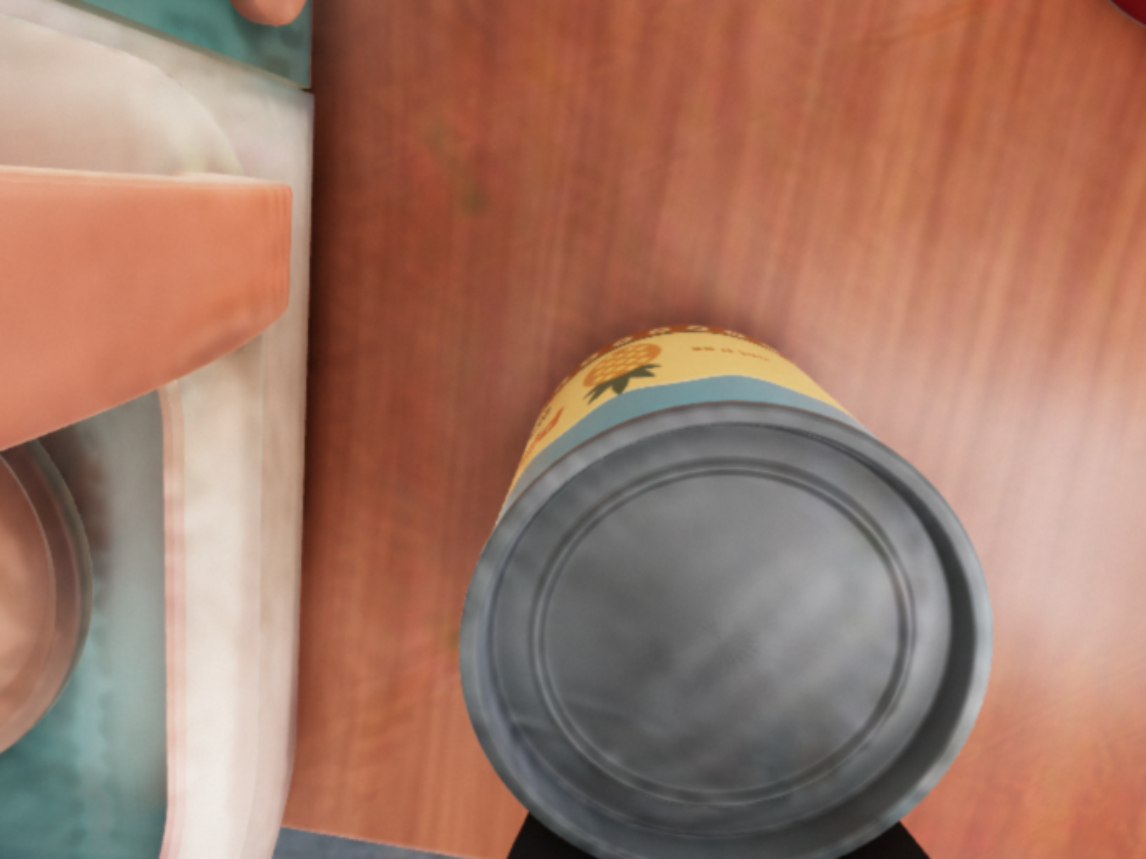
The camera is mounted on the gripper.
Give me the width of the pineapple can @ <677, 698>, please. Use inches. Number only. 2.6
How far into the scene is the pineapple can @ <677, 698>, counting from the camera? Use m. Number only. 0.087
